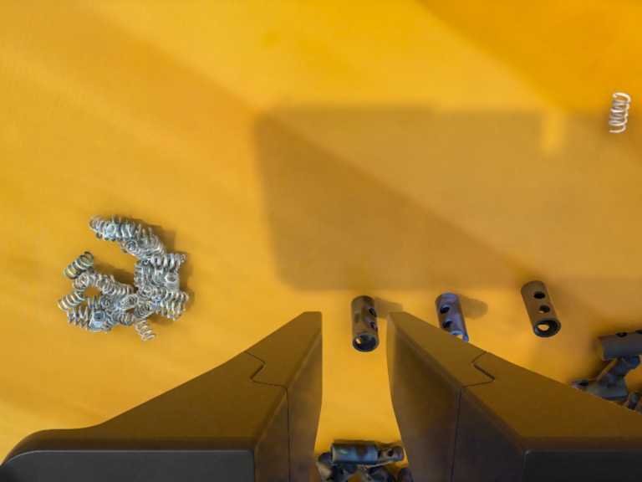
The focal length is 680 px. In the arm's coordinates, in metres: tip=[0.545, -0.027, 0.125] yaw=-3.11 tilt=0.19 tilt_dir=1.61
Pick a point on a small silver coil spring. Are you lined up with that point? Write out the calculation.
Small silver coil spring: pixel (73, 263)
Where the gripper would land: (345, 176)
Offset right in the image: about -0.086 m
Offset up in the image: about -0.030 m
Image right, in the arm's axes = (cos(yaw), sin(yaw)) = (cos(-3.11), sin(-3.11)) = (-1.000, -0.032)
Image up, in the arm's axes = (-sin(yaw), cos(yaw)) = (0.032, -1.000)
Move = offset right * image right + offset up * image up = -0.086 * (-1.000, -0.032) + (-0.030) * (0.032, -1.000) = (0.085, 0.033) m
Goal = tip + move = (0.545, -0.027) + (0.085, 0.033) = (0.630, 0.006) m
Length of the move = sqrt(0.085^2 + 0.033^2) = 0.091 m
Lined up (within 0.02 m)? 0.091 >= 0.02, so no
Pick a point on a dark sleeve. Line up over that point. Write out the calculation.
Dark sleeve: pixel (534, 291)
Where the gripper would land: (345, 176)
Offset right in the image: about 0.061 m
Offset up in the image: about -0.039 m
Image right, in the arm's axes = (cos(yaw), sin(yaw)) = (cos(-3.11), sin(-3.11)) = (-1.000, -0.032)
Image up, in the arm's axes = (-sin(yaw), cos(yaw)) = (0.032, -1.000)
Move = offset right * image right + offset up * image up = 0.061 * (-1.000, -0.032) + (-0.039) * (0.032, -1.000) = (-0.062, 0.037) m
Goal = tip + move = (0.545, -0.027) + (-0.062, 0.037) = (0.483, 0.010) m
Length of the move = sqrt((-0.062)^2 + 0.037^2) = 0.072 m
Lined up already (within 0.02 m)? 0.072 >= 0.02, so no
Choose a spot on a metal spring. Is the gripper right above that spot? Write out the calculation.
Metal spring: pixel (617, 110)
Where the gripper would land: (345, 176)
Offset right in the image: about 0.072 m
Offset up in the image: about 0.023 m
Image right, in the arm's axes = (cos(yaw), sin(yaw)) = (cos(-3.11), sin(-3.11)) = (-1.000, -0.032)
Image up, in the arm's axes = (-sin(yaw), cos(yaw)) = (0.032, -1.000)
Move = offset right * image right + offset up * image up = 0.072 * (-1.000, -0.032) + 0.023 * (0.032, -1.000) = (-0.071, -0.025) m
Goal = tip + move = (0.545, -0.027) + (-0.071, -0.025) = (0.474, -0.052) m
Length of the move = sqrt((-0.071)^2 + (-0.025)^2) = 0.075 m
Lined up (within 0.02 m)? 0.075 >= 0.02, so no
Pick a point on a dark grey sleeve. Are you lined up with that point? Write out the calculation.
Dark grey sleeve: pixel (620, 343)
Where the gripper would land: (345, 176)
Offset right in the image: about 0.094 m
Offset up in the image: about -0.062 m
Image right, in the arm's axes = (cos(yaw), sin(yaw)) = (cos(-3.11), sin(-3.11)) = (-1.000, -0.032)
Image up, in the arm's axes = (-sin(yaw), cos(yaw)) = (0.032, -1.000)
Move = offset right * image right + offset up * image up = 0.094 * (-1.000, -0.032) + (-0.062) * (0.032, -1.000) = (-0.096, 0.059) m
Goal = tip + move = (0.545, -0.027) + (-0.096, 0.059) = (0.449, 0.032) m
Length of the move = sqrt((-0.096)^2 + 0.059^2) = 0.113 m
Lined up (within 0.02 m)? 0.113 >= 0.02, so no
